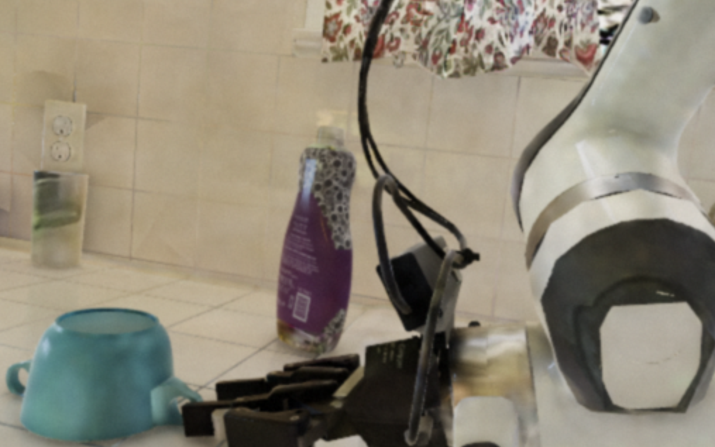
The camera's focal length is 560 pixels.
line length the purple soap bottle at column 326, row 244 to the surface at column 344, row 337	13.7 centimetres
straight-line distance the blue cup at column 86, row 354 to the glass at column 50, row 188	54.1 centimetres
the purple soap bottle at column 326, row 244 distance to camera	55.2 centimetres
